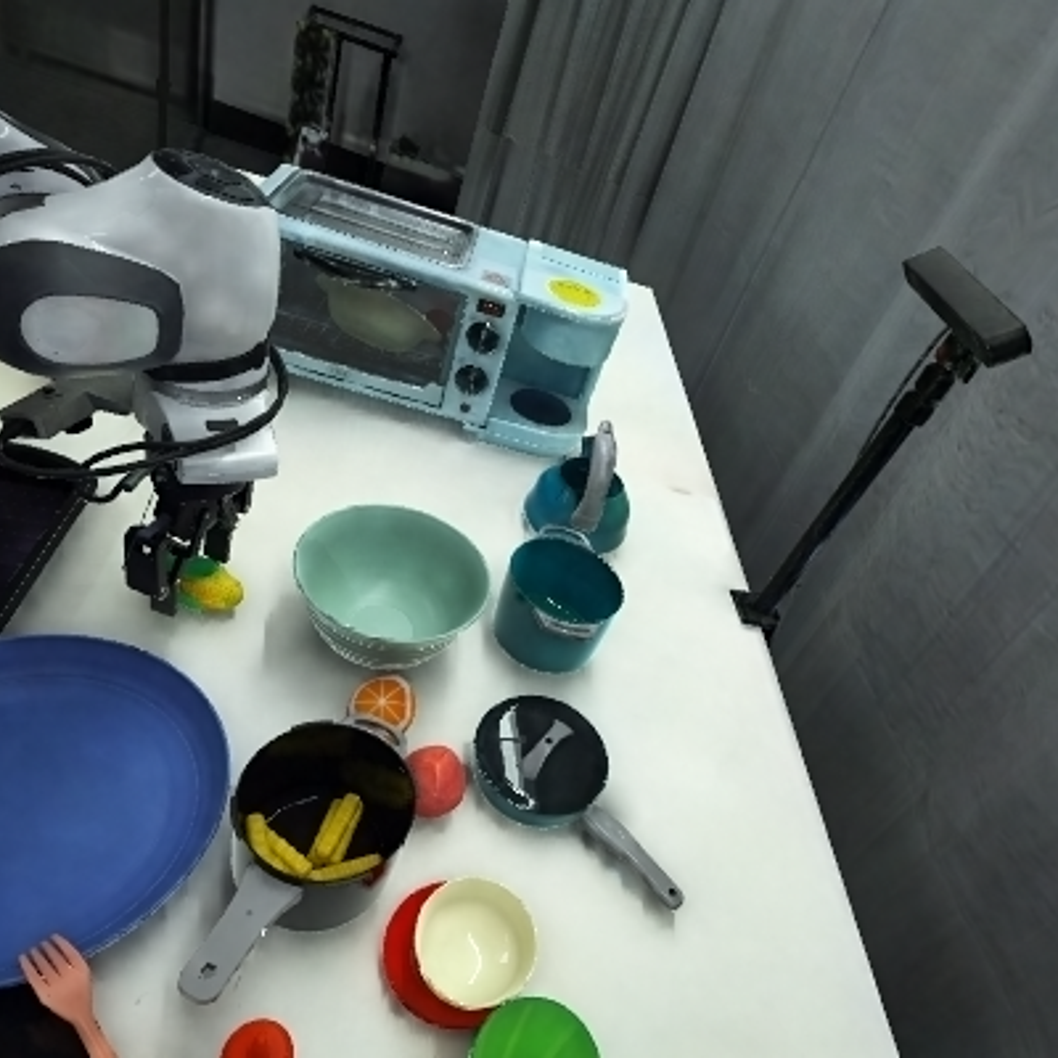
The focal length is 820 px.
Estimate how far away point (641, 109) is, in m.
1.963
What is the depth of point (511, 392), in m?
1.068
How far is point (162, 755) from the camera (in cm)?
59.6
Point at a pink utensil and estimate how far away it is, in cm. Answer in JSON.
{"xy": [72, 977], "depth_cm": 44.7}
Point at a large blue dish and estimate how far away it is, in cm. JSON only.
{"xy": [112, 805], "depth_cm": 55.7}
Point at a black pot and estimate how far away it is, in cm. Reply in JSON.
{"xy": [289, 794], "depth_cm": 60.0}
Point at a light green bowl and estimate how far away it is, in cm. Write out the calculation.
Location: (437, 580)
Edge pixels: (312, 620), (470, 541)
Size in pixels = sqrt((470 - 312)**2 + (620 - 541)**2) = 177 px
Real size ~ 15.9 cm
Depth = focal length * real size / size in pixels = 820 * 15.9 / 177 = 73.7 cm
